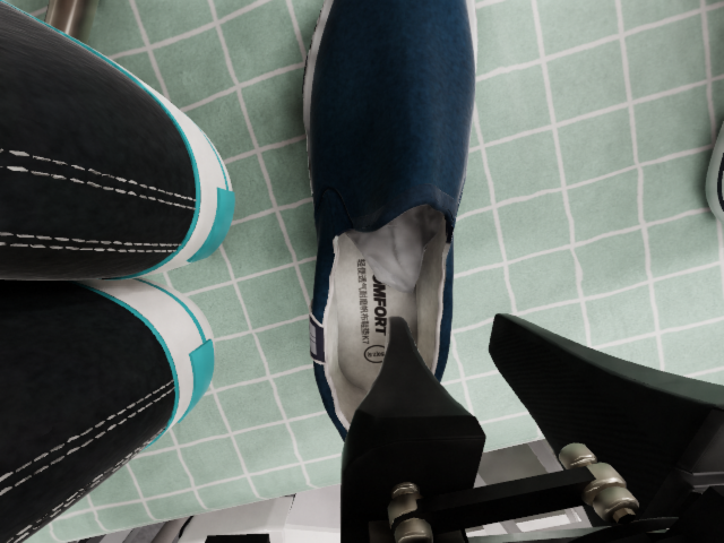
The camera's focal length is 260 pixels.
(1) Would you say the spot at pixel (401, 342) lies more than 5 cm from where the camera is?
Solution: Yes
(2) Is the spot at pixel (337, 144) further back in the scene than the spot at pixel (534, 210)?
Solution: No
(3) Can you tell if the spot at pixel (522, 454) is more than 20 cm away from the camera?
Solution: Yes
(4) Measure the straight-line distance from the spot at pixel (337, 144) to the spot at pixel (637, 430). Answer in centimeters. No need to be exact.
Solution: 14 cm
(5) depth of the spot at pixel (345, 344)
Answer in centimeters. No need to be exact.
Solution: 17 cm
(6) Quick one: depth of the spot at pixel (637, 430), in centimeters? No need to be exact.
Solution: 6 cm
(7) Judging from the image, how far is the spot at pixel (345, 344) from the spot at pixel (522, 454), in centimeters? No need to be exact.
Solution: 40 cm
